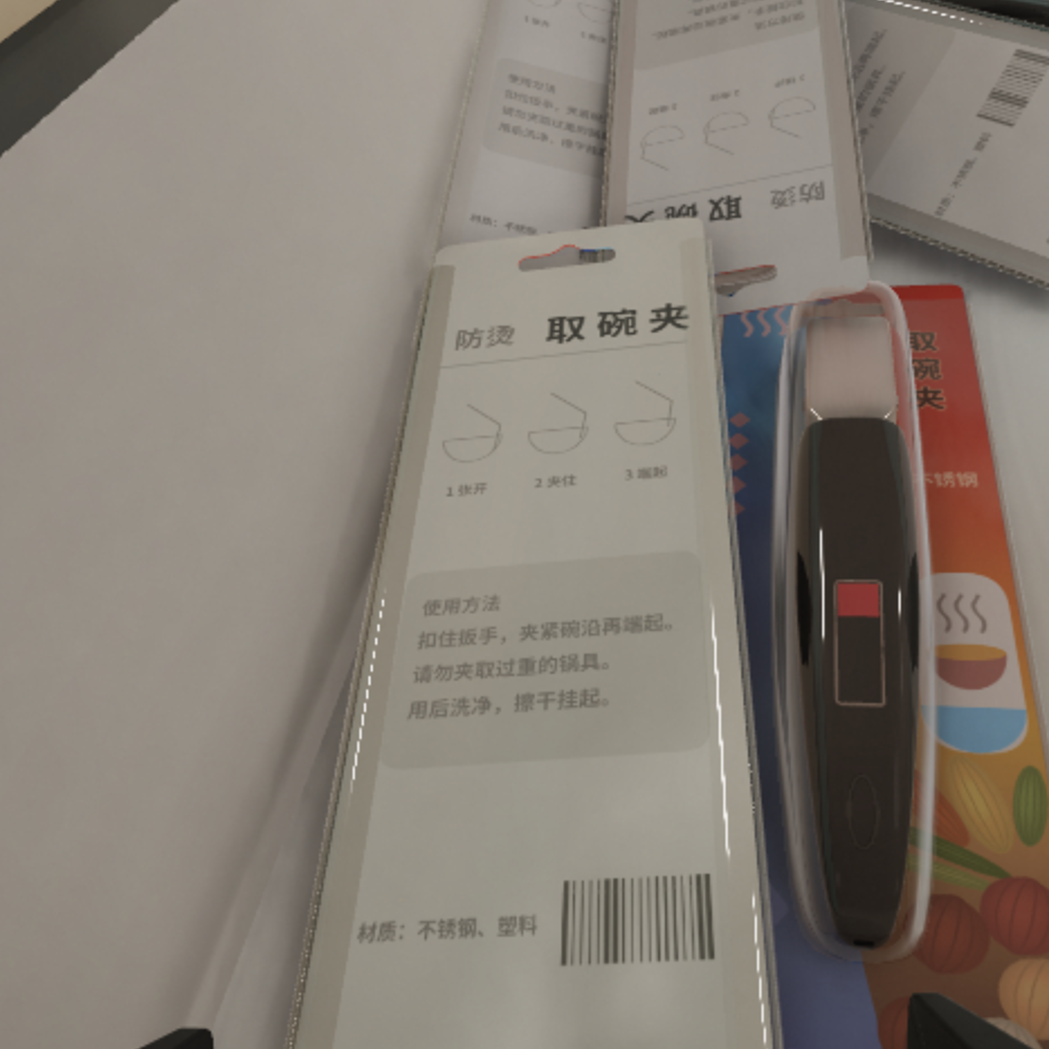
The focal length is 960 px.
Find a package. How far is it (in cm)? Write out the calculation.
Pixel: (1045, 169)
Edge pixels: (977, 262), (1035, 22)
Apparent span = sqrt((1035 - 977)^2 + (262 - 22)^2) = 247 px
True span: about 7.6 cm
Distance from the camera = focal length * true span / apparent span = 960 * 7.6 / 247 = 29.5 cm
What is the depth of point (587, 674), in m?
0.171
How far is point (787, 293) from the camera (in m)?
0.241
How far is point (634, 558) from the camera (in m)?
0.185
